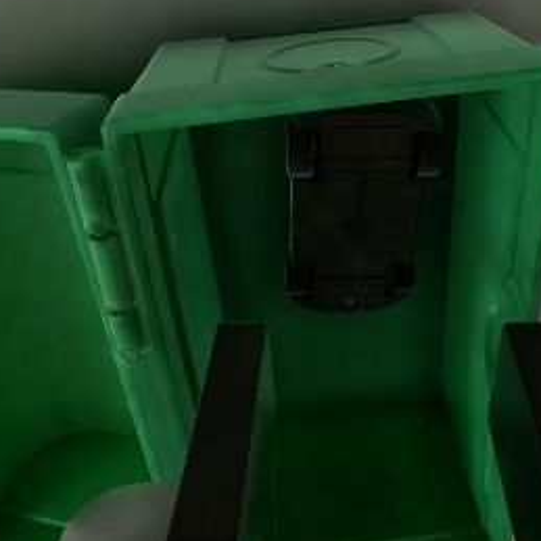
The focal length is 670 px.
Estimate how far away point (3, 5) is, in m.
0.148
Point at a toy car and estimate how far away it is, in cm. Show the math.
Pixel: (397, 143)
Endpoints: (290, 203), (425, 205)
Span in pixels = √((425 - 290)² + (205 - 203)²) = 135 px
Real span ≈ 3.1 cm
Distance = focal length × real span / span in pixels = 670 × 3.1 / 135 = 15.4 cm
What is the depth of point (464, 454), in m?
0.204
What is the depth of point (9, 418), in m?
0.198
